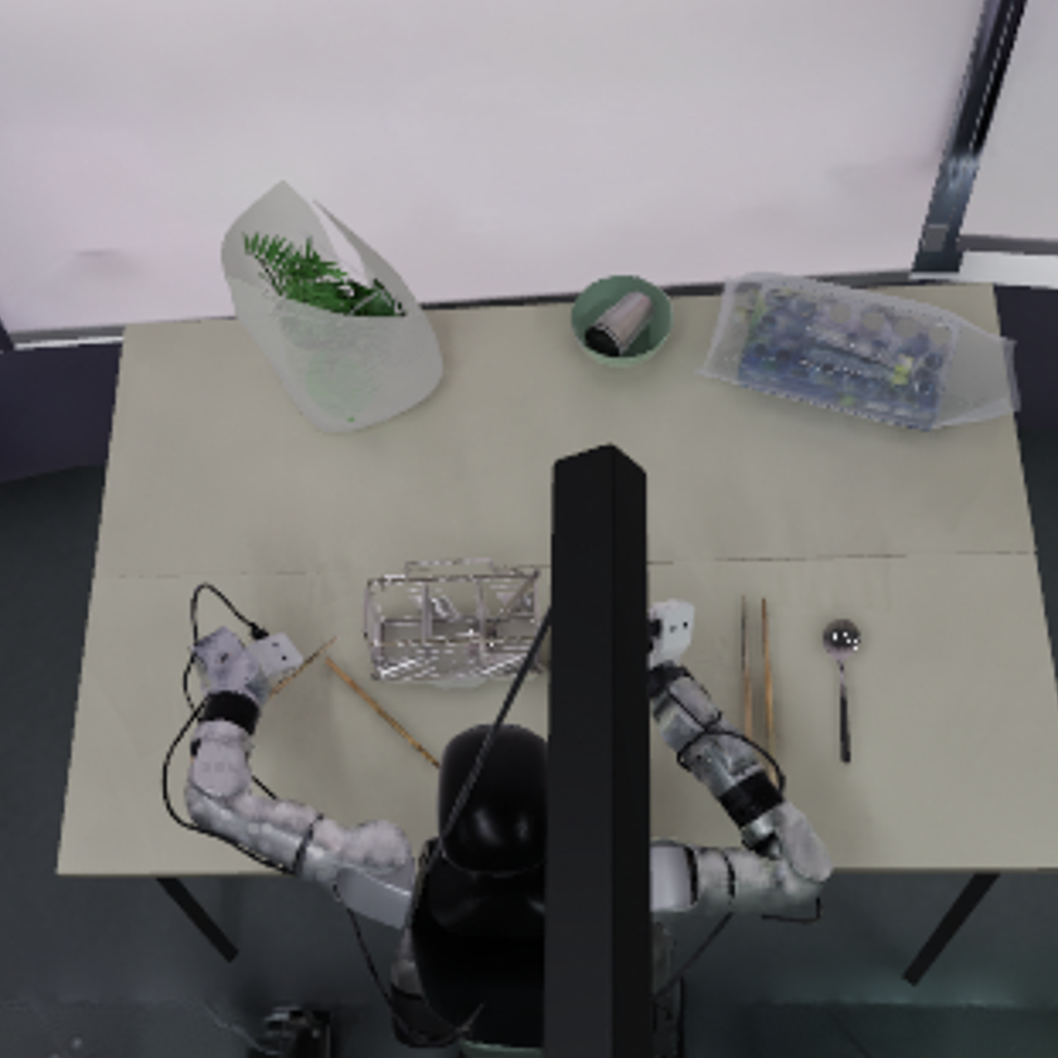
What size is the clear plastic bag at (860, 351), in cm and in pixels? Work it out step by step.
True size ~ 38.8 cm
Edges: (718, 316), (1017, 391)
Size in pixels = sqrt((1017 - 718)**2 + (391 - 316)**2) = 308 px
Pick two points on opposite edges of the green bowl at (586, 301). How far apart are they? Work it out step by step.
True size ~ 13.4 cm
Edges: (572, 321), (673, 321)
Size in pixels = 673 - 572 = 101 px
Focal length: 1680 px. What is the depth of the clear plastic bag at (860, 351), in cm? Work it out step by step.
Depth = focal length * true size / size in pixels = 1680 * 38.8 / 308 = 211.6 cm
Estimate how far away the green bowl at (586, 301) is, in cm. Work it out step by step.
Depth = focal length * true size / size in pixels = 1680 * 13.4 / 101 = 222.9 cm
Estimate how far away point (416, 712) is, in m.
2.078
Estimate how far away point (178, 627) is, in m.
2.169
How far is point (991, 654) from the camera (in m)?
2.025
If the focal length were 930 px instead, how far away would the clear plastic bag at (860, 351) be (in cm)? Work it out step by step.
Depth = focal length * true size / size in pixels = 930 * 38.8 / 308 = 117.2 cm
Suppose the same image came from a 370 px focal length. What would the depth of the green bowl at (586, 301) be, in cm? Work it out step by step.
Depth = focal length * true size / size in pixels = 370 * 13.4 / 101 = 49.1 cm
